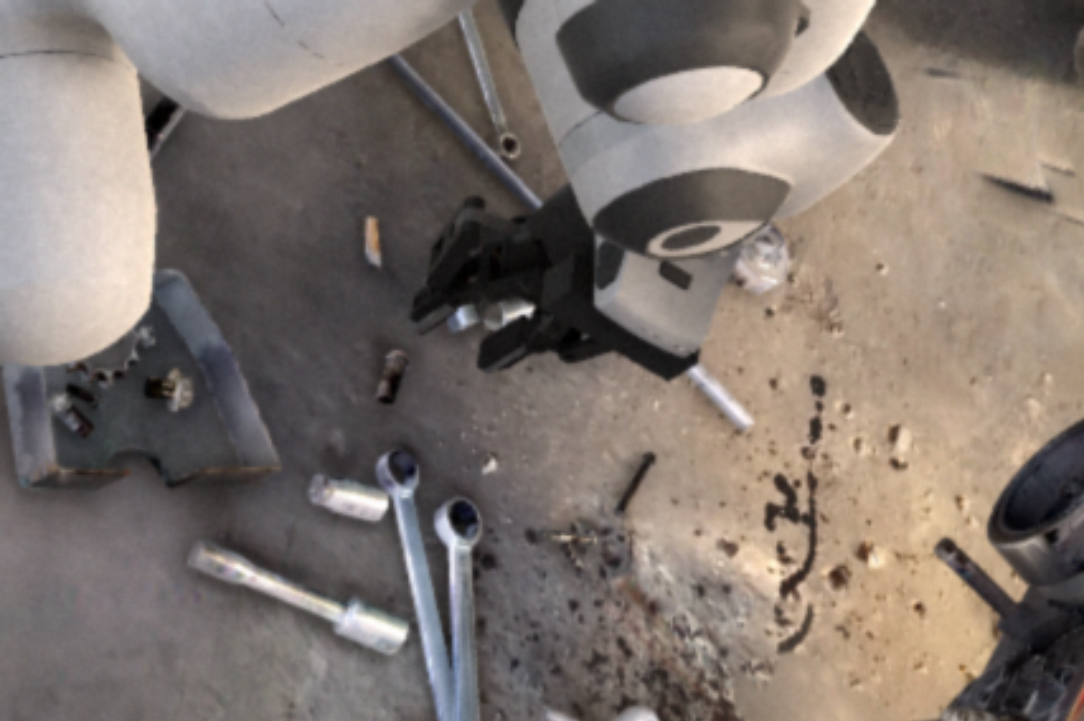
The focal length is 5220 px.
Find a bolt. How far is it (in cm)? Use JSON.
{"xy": [387, 384], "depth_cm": 297.1}
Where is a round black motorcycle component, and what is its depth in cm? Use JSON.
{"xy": [1067, 488], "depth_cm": 288.0}
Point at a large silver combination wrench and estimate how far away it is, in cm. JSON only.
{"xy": [463, 567], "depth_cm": 296.2}
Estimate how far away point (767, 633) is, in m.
3.114
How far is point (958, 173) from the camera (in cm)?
335.6
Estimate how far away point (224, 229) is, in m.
2.943
